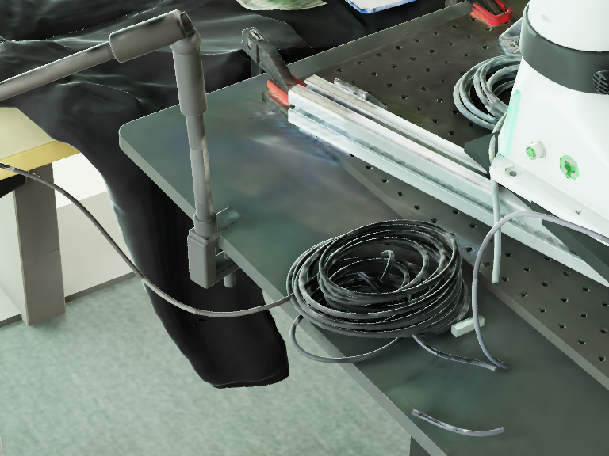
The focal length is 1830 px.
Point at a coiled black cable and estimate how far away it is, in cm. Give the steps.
Pixel: (319, 314)
Edge pixels: (296, 317), (461, 258)
Size in the image = √((461 - 296)² + (317 - 258)²) = 175 px
Real size ≈ 15.3 cm
Depth = focal length · real size / size in the image = 1830 · 15.3 / 175 = 160.0 cm
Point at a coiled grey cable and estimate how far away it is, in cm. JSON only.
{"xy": [511, 63], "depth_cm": 188.3}
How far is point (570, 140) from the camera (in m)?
1.597
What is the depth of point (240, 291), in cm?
209.6
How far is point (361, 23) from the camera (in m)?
2.026
